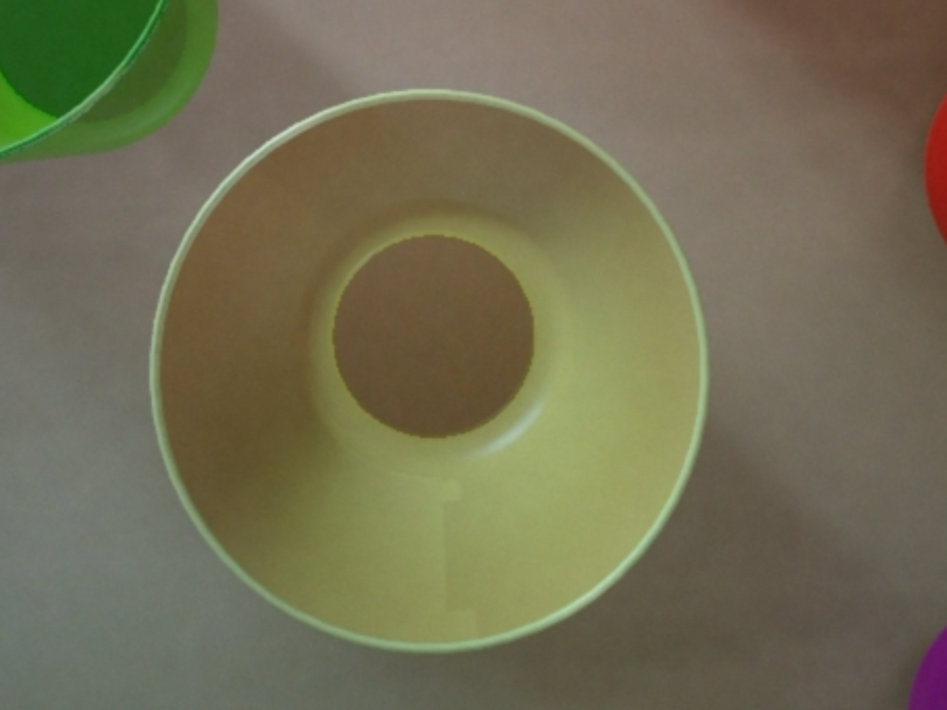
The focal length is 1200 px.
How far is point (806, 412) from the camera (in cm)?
24.9
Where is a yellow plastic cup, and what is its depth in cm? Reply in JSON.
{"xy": [385, 397], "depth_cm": 24.7}
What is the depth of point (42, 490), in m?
0.247
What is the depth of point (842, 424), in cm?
24.9
